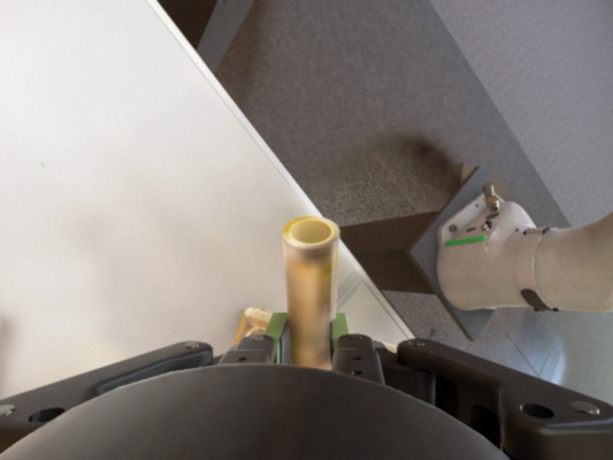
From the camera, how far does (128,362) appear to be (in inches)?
4.25

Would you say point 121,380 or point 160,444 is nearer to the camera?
point 160,444

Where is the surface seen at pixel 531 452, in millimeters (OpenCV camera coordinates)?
(42, 41, 70)

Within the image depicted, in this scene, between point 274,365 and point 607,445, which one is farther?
point 607,445

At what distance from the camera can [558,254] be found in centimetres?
47.5

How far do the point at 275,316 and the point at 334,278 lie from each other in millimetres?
35

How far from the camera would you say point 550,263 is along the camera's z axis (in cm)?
48.2

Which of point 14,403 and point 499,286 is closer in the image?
point 14,403

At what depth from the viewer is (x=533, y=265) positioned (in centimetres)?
50.1

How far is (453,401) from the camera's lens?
0.110m

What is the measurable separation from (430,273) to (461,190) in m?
0.163

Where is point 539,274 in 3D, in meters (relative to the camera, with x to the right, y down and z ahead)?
(0.303, 0.058, 0.494)

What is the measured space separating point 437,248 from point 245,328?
1.145 feet

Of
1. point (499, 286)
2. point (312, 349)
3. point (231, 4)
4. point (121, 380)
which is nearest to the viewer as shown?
point (121, 380)

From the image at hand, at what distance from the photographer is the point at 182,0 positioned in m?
0.688

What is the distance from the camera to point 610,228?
406mm

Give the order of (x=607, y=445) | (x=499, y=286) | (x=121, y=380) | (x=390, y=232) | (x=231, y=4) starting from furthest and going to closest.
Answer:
(x=390, y=232), (x=231, y=4), (x=499, y=286), (x=121, y=380), (x=607, y=445)

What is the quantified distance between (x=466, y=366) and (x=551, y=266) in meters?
0.467

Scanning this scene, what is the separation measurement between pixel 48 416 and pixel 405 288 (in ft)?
2.614

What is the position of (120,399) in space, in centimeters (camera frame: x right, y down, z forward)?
(-1.6, 1.4, 3.4)

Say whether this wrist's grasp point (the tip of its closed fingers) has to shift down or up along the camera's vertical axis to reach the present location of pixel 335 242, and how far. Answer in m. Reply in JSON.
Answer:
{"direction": "up", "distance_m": 0.043}

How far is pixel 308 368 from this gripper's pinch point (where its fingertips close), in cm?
13.7

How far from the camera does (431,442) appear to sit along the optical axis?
0.029 meters

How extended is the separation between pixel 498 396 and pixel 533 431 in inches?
0.68

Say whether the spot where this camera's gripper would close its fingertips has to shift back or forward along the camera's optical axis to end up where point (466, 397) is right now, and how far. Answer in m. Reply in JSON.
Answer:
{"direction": "back", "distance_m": 0.073}

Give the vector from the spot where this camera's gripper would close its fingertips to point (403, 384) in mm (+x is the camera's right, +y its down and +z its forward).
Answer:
(26, -2, -57)

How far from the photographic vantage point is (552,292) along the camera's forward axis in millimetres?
486
